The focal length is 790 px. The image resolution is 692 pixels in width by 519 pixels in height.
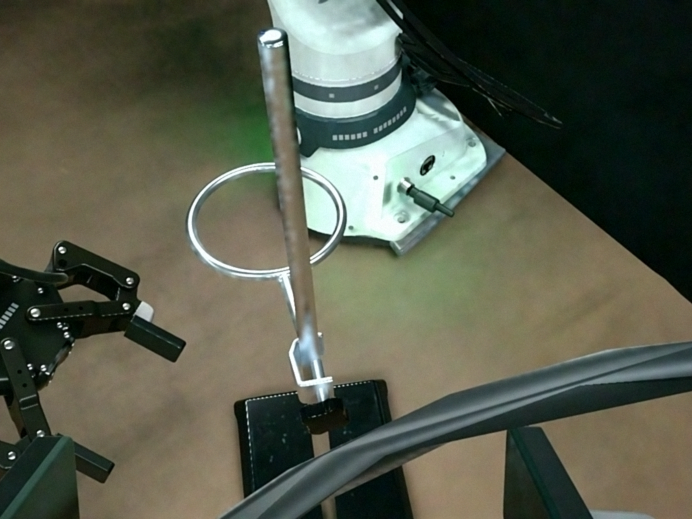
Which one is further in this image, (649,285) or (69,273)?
(649,285)

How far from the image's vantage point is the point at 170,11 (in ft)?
3.547

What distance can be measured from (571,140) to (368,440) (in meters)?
0.756

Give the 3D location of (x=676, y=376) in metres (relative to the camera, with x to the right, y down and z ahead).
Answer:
(0.033, 0.012, 0.081)

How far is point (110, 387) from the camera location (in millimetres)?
717

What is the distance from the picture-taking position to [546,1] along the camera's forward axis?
0.732 m

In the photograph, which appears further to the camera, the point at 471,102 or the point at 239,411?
the point at 471,102

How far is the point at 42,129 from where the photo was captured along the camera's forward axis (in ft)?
3.081

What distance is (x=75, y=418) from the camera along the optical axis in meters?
0.699

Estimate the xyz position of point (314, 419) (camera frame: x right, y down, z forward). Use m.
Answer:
(-0.013, 0.067, 0.330)

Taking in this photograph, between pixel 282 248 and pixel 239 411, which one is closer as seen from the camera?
pixel 239 411

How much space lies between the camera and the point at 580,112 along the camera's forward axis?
2.501ft

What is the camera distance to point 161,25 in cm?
106.1

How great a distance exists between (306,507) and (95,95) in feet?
3.198

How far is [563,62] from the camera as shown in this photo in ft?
2.461

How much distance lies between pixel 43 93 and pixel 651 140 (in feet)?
2.334

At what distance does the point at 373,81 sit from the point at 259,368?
277 millimetres
